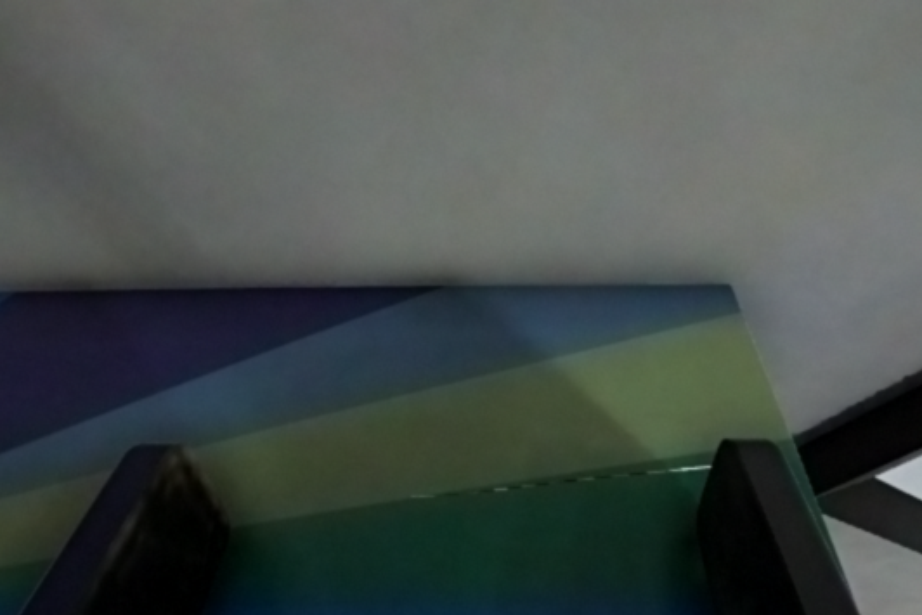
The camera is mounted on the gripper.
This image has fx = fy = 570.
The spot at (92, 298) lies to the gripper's left.
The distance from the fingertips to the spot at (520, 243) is 49 millimeters.
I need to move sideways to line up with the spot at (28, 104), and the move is 73 millimeters to the left.
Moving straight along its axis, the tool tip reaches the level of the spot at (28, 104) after 40 millimeters.
